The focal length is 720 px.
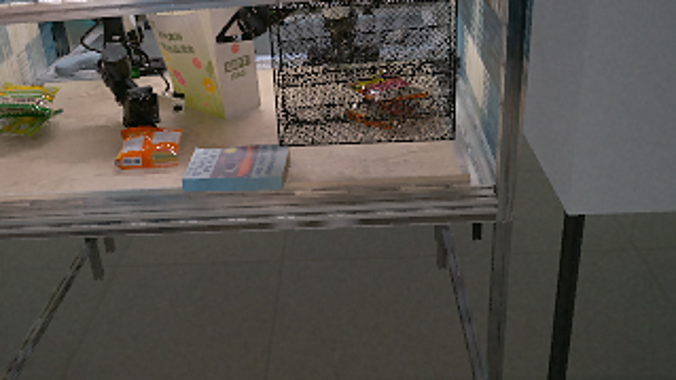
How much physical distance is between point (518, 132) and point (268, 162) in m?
0.468

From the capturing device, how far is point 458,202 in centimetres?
134.8

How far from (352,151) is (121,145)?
1.725ft

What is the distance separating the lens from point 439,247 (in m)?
2.388

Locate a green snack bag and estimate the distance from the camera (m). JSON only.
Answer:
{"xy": [26, 100], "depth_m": 1.624}

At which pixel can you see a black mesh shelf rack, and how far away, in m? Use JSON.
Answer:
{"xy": [424, 64], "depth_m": 1.253}

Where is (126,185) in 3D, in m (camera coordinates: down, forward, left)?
(-0.009, 1.403, 0.423)

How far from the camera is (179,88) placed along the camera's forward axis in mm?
1762

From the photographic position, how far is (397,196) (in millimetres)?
1376

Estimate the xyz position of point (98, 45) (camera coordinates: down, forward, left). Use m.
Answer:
(-0.482, 2.342, 0.800)

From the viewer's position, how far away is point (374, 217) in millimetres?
1366

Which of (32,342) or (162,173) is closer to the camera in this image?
(162,173)

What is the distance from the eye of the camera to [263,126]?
1.634 m

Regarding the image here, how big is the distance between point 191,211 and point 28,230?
1.101 ft

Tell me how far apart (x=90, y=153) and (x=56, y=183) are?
0.143m

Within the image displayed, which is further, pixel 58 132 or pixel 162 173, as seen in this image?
pixel 58 132

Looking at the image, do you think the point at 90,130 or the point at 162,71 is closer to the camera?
the point at 90,130

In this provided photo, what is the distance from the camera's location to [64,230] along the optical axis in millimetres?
1388

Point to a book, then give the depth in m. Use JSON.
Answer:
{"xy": [257, 158], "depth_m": 1.413}

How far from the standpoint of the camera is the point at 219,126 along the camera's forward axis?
64.93 inches
